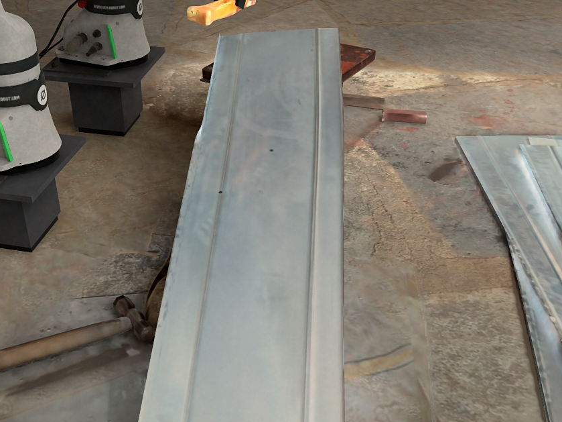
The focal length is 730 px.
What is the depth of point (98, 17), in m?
1.64
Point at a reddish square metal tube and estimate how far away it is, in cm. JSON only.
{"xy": [422, 116], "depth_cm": 180.3}
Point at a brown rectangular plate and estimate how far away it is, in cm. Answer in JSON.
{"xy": [357, 102], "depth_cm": 191.6}
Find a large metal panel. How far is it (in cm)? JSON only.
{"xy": [220, 343], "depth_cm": 97.4}
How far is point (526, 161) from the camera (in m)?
1.63
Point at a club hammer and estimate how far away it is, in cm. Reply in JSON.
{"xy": [46, 349], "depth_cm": 114.8}
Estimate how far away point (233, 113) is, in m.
1.29
